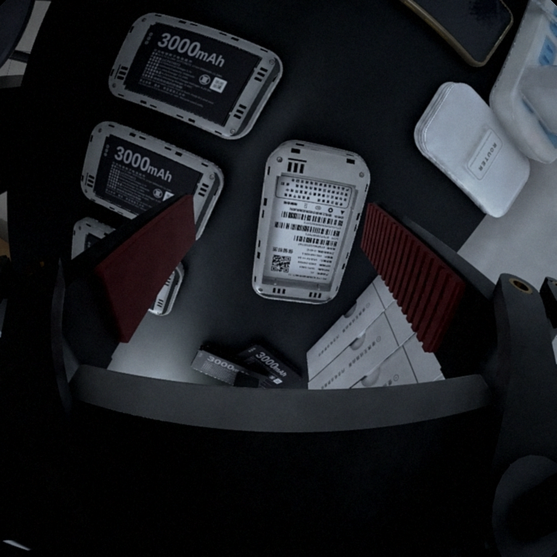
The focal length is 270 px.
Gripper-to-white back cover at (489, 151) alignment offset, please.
right by 15.3 cm; up by 4.7 cm
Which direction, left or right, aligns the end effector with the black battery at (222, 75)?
left
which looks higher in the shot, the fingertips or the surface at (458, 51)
the surface at (458, 51)
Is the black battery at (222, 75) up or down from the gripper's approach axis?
up
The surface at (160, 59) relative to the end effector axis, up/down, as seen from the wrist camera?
up by 9.3 cm
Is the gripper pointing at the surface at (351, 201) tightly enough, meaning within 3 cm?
no
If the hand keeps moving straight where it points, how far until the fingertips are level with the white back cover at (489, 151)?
4.5 cm
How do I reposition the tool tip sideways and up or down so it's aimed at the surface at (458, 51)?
right by 12.4 cm; up by 11.7 cm
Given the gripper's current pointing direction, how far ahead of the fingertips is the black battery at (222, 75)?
4.5 cm
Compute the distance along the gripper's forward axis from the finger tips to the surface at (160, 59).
4.4 cm
